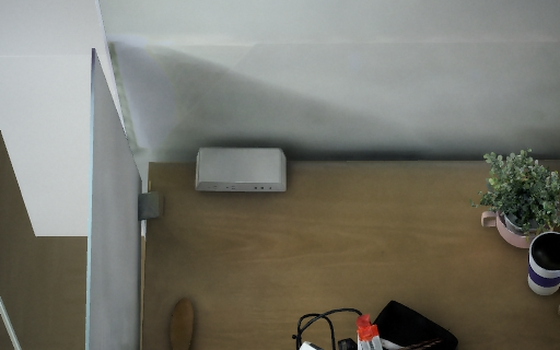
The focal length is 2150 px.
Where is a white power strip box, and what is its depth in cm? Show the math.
Location: (216, 173)
Edges: (196, 168), (286, 168)
Size in pixels = 286 - 196 = 90 px
True size ≈ 19.0 cm
Depth = focal length · true size / size in pixels = 2150 · 19.0 / 90 = 453.9 cm
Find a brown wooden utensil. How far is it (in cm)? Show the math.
Location: (185, 310)
Edges: (170, 323), (193, 323)
Size in pixels = 193 - 170 = 23 px
True size ≈ 4.7 cm
Depth = focal length · true size / size in pixels = 2150 · 4.7 / 23 = 439.3 cm
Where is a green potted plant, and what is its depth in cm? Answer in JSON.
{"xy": [533, 208], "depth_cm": 436.0}
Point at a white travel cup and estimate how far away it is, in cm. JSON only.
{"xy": [541, 282], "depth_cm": 434.2}
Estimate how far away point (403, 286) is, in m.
4.439
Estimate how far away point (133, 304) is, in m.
4.390
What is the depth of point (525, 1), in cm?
397.2
